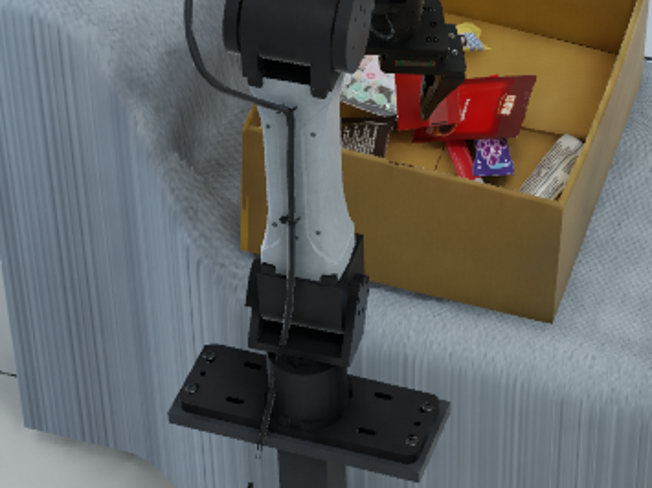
the spot at pixel (x=618, y=301)–the red drink sachet at (x=489, y=109) distance: 21 centimetres.
true distance the spot at pixel (x=283, y=4) to the spot at pixel (x=188, y=476): 73 centimetres.
camera-to-red drink sachet at (x=489, y=109) distance: 228 centimetres.
farther one between the spot at pixel (x=127, y=349) and the spot at pixel (x=283, y=4): The spot at pixel (x=127, y=349).
the spot at pixel (x=140, y=17) z-depth: 225 centimetres.
depth order the spot at pixel (x=618, y=301) vs the spot at pixel (x=41, y=461) - farther: The spot at pixel (x=41, y=461).
the spot at pixel (x=188, y=476) distance to camera: 247 centimetres.
